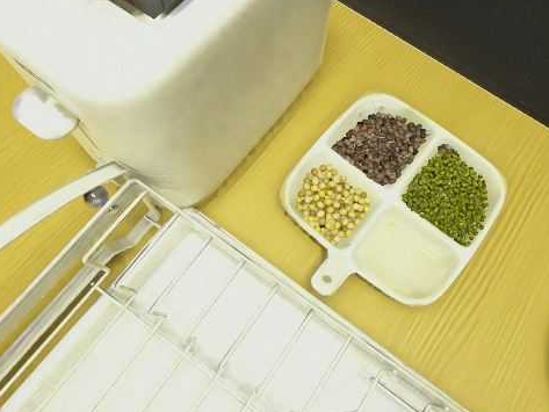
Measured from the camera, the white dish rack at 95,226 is 24.9 centimetres away.
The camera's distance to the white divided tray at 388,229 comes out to 33.3 centimetres.
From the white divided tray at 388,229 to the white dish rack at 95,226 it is 23.5 centimetres.
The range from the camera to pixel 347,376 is 28.6 centimetres.
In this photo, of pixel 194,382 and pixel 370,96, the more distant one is pixel 370,96.
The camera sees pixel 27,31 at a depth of 19.1 centimetres.
